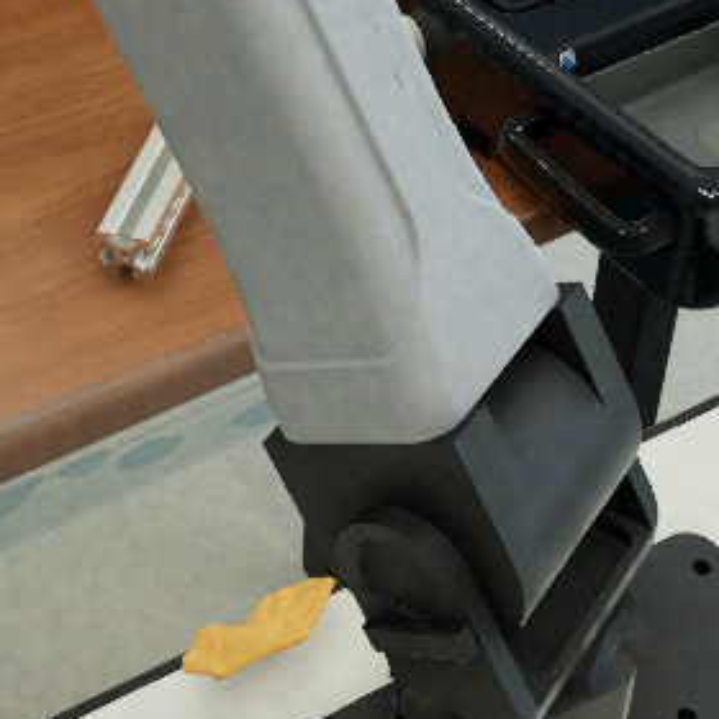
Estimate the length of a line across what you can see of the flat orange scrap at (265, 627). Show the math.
Physical size: about 5.2 cm
Edges: (182, 669), (328, 597)
Size in the image = sqrt((328 - 182)^2 + (669 - 597)^2) = 163 px
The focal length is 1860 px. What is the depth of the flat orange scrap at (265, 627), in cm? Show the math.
Depth = focal length * physical size / size in the image = 1860 * 5.2 / 163 = 59.3 cm
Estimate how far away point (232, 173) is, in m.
0.432
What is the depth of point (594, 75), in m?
0.747
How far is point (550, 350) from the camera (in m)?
0.471
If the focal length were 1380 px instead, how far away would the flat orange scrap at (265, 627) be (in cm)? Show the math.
Depth = focal length * physical size / size in the image = 1380 * 5.2 / 163 = 44.0 cm
